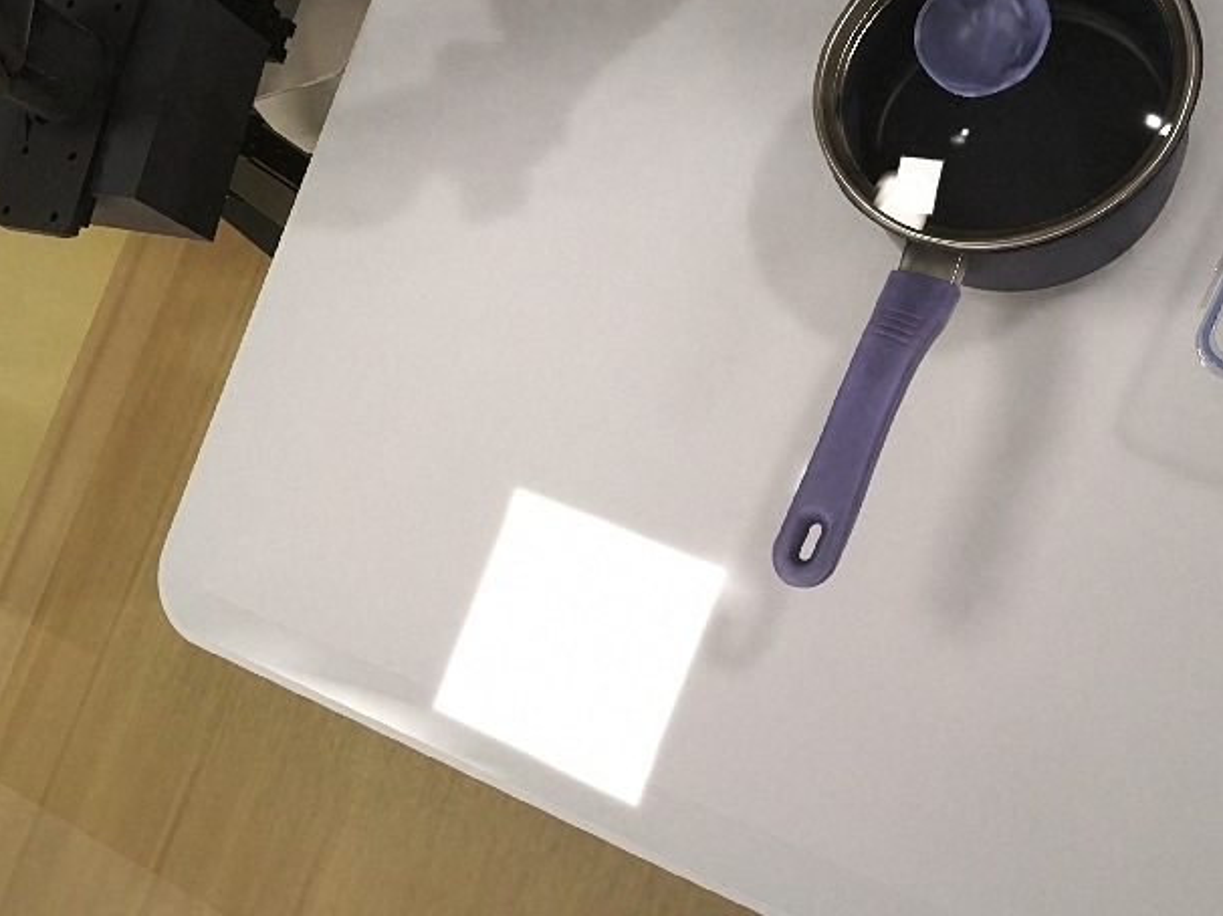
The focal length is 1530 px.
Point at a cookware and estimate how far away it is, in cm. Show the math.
Position in the image: (927, 118)
Endpoints: (811, 98), (1194, 98)
Size in the image = 1194 - 811 = 383 px
Actual size ~ 16.8 cm
Distance from the camera = focal length * actual size / size in the image = 1530 * 16.8 / 383 = 67.1 cm
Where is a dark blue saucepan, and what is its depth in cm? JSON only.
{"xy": [840, 491], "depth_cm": 67.2}
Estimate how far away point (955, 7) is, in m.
0.670
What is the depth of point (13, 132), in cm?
97.4
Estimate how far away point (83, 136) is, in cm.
94.9
